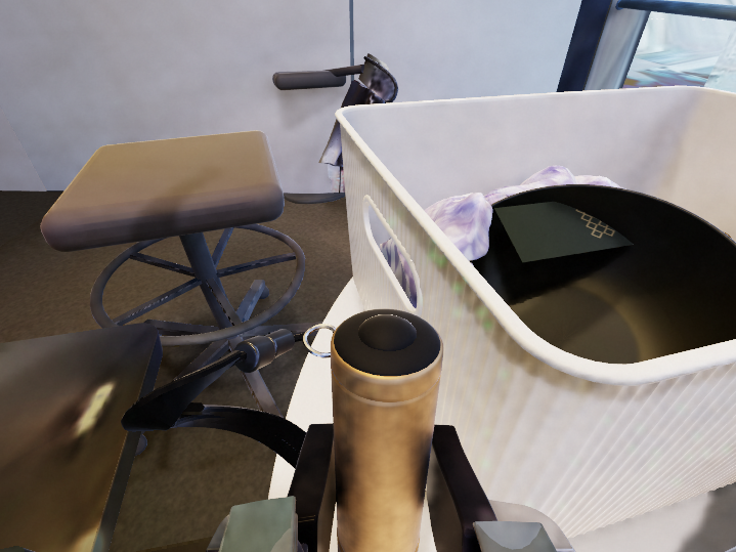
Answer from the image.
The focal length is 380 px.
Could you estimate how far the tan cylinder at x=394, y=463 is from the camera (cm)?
8.0 centimetres

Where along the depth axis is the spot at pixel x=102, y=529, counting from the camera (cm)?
21.8 centimetres

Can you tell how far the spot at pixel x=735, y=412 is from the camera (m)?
0.136 metres

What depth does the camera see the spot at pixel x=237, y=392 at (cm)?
115.8 centimetres

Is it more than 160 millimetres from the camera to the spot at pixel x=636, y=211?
yes

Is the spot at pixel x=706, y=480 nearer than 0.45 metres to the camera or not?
yes

